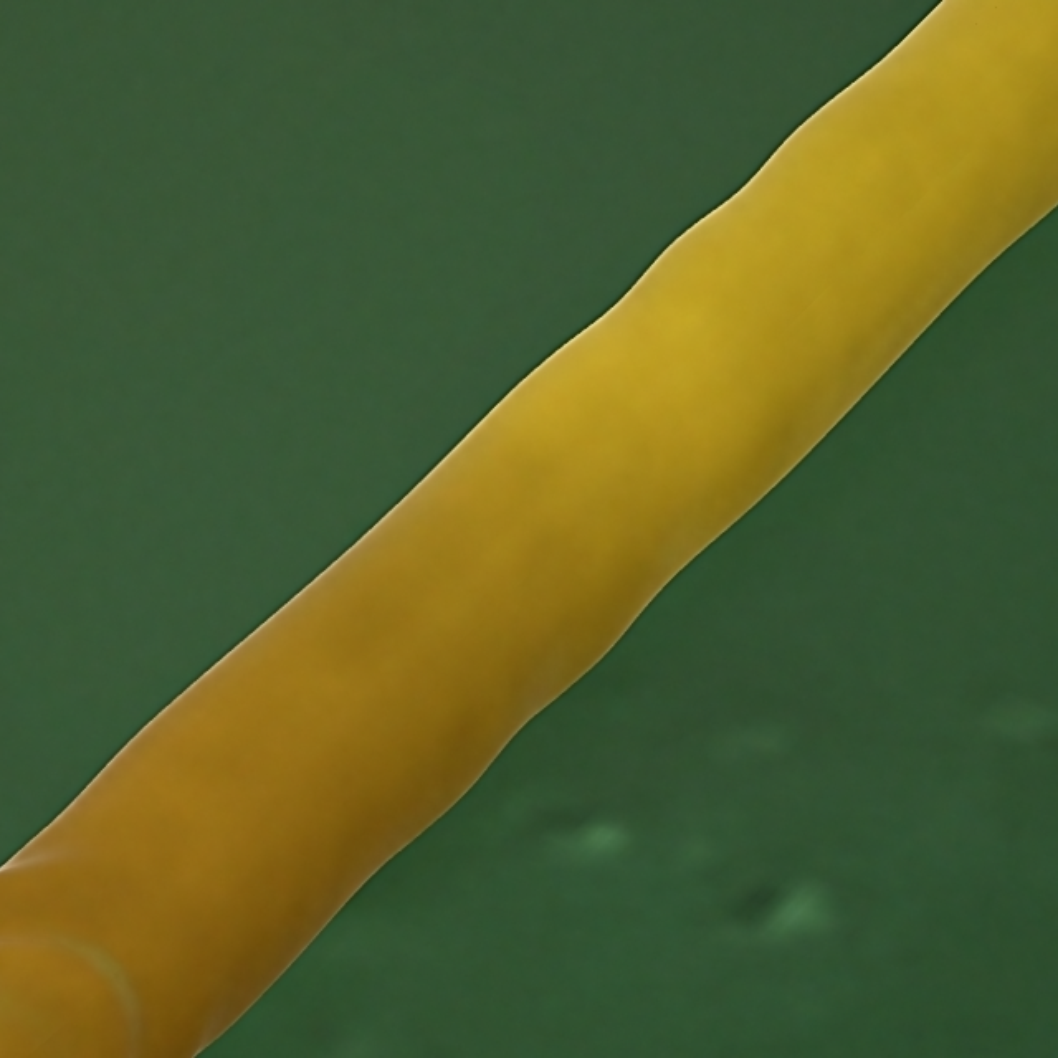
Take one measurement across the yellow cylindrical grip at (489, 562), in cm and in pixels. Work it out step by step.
True size ~ 3.5 cm
Edges: (418, 482), (586, 672)
Size in the image = sqrt((586 - 418)**2 + (672 - 482)**2) = 254 px
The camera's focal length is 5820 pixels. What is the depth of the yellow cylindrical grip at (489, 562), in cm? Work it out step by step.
Distance from the camera = focal length * true size / size in the image = 5820 * 3.5 / 254 = 80.2 cm
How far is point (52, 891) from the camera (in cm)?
72.7
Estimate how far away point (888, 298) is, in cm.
85.3
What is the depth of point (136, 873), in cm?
73.2
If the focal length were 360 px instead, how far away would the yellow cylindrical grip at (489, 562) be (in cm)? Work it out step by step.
Distance from the camera = focal length * true size / size in the image = 360 * 3.5 / 254 = 5.0 cm
